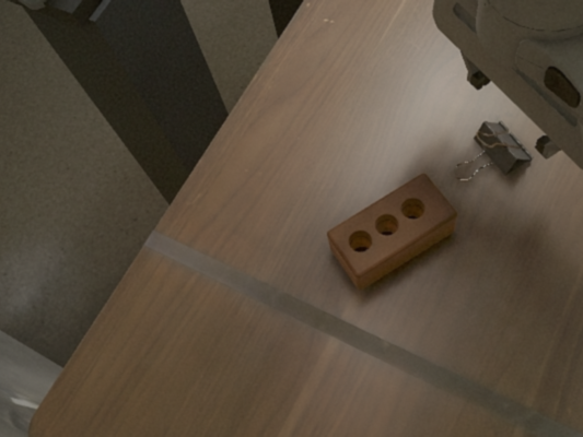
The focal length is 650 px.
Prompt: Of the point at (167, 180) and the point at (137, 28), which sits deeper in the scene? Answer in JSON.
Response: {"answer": "point at (167, 180)"}

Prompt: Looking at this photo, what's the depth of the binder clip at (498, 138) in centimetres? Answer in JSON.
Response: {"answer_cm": 62.4}

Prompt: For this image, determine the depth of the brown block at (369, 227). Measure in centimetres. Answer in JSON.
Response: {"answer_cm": 59.0}

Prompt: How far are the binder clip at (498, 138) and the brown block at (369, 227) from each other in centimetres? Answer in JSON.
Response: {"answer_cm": 15.8}

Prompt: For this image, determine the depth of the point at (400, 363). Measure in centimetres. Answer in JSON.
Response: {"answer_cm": 57.6}

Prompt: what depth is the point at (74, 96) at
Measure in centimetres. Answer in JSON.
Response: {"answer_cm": 188.2}

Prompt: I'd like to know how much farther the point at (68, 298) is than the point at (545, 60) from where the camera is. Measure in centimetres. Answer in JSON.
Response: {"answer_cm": 118.5}

